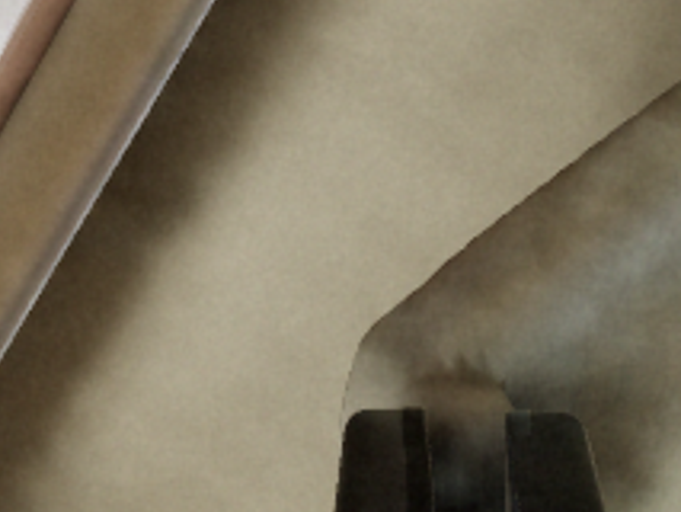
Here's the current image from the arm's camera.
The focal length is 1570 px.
- Any idea how far the point at x=596, y=116 is from the point at x=477, y=273, in inches?
- 3.0 inches
- What distance is the point at x=676, y=356 from the camera at, in inches?
- 5.5 inches
- So which is further, the point at x=477, y=273 or the point at x=596, y=116?
- the point at x=596, y=116
